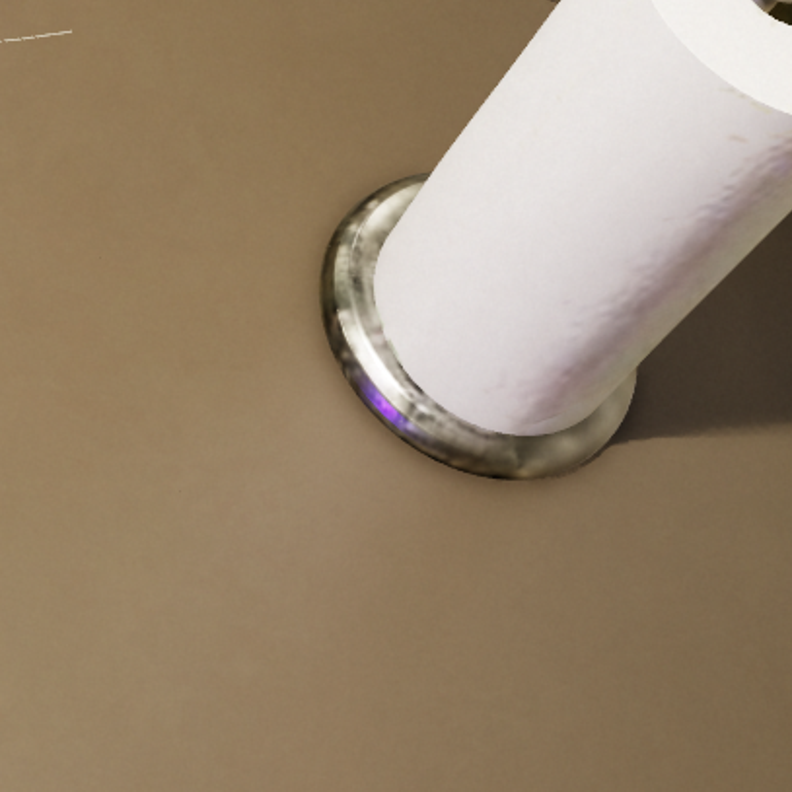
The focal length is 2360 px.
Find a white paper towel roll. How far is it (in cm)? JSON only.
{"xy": [530, 329], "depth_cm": 109.6}
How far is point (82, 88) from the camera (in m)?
1.192
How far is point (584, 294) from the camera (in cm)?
106.9
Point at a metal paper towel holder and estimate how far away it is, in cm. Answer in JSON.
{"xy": [337, 300], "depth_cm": 117.4}
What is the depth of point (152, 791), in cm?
101.9
